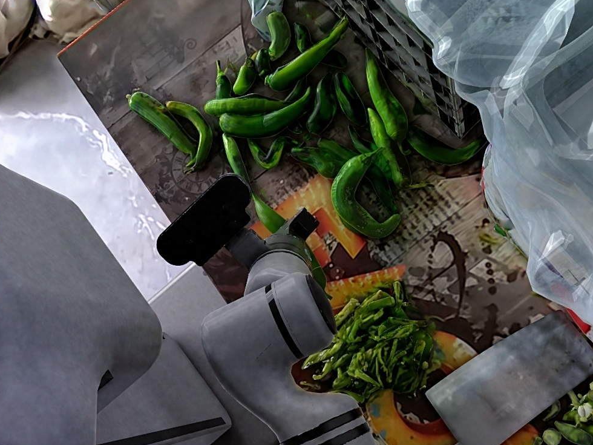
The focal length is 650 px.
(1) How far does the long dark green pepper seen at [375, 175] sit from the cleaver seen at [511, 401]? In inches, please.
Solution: Close to 11.7 inches.
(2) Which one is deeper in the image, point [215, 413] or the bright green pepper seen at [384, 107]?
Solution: Point [215, 413] is further.
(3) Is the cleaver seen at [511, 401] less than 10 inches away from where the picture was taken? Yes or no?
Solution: No
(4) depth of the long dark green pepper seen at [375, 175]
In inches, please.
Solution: Roughly 31.2 inches.
